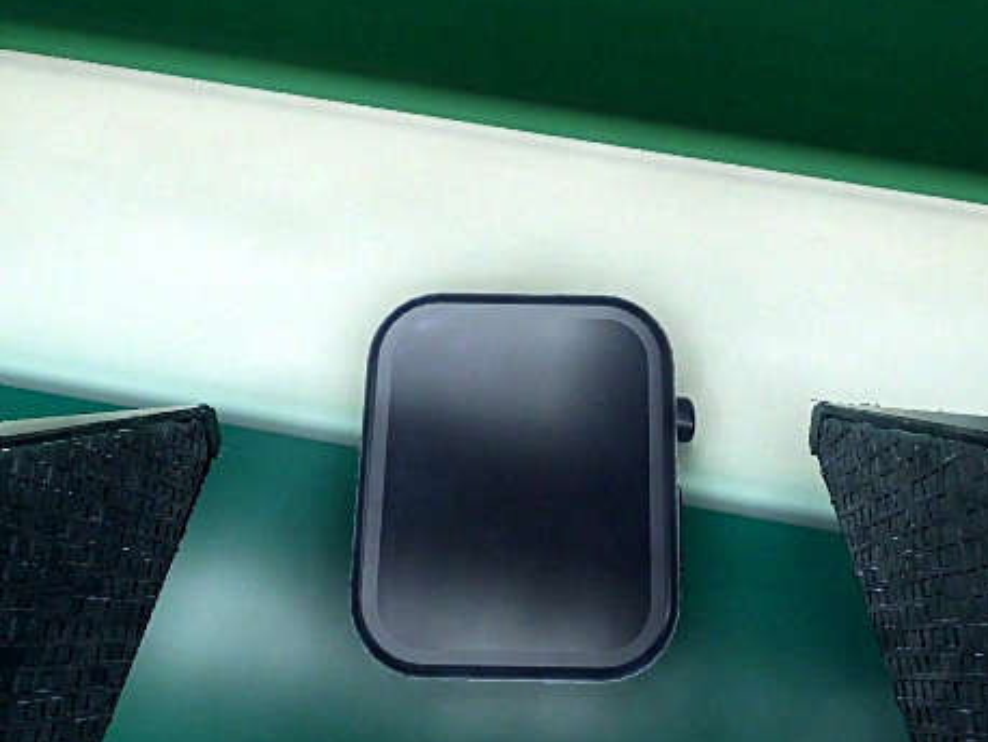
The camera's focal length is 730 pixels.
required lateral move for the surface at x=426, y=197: left
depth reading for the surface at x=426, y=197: 4.2 inches
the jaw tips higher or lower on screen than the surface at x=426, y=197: lower
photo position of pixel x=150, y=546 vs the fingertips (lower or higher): lower
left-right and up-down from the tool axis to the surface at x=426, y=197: left 0.5 inches / up 0.6 inches
